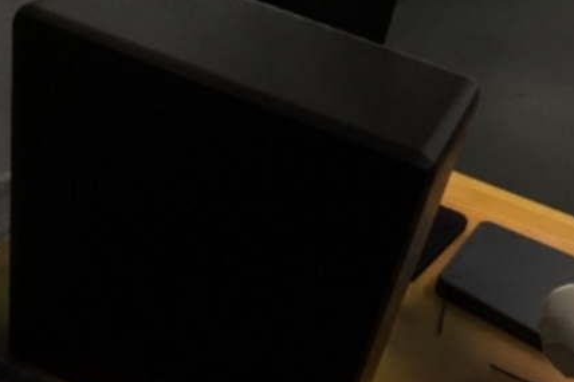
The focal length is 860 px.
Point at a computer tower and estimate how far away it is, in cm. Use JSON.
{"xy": [141, 192], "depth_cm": 89.3}
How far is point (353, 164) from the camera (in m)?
0.77
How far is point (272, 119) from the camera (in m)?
0.79
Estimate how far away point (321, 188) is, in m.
0.80
